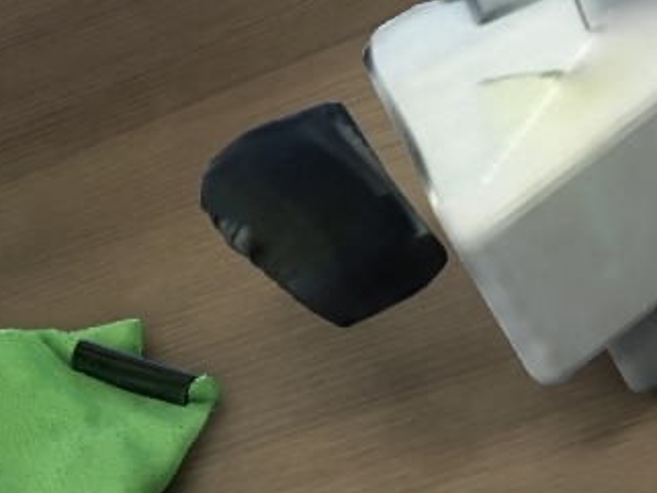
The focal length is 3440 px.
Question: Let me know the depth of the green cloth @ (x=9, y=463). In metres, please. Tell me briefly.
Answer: Roughly 1.20 m from the viewpoint.

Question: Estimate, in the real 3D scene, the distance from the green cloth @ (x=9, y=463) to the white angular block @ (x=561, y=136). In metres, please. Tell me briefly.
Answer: I'd say 0.26 m.

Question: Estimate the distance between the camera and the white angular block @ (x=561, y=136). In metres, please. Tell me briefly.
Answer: About 1.06 m.

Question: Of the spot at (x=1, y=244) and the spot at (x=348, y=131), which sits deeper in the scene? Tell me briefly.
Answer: The spot at (x=1, y=244) sits farther back.

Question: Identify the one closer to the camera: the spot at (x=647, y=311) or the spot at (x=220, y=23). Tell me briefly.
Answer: I'd say the spot at (x=647, y=311).

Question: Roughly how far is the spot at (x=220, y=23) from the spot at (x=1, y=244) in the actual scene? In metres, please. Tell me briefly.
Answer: Looks like 0.13 m.

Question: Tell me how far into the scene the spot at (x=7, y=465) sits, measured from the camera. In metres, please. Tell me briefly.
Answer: Its depth is about 1.20 m.

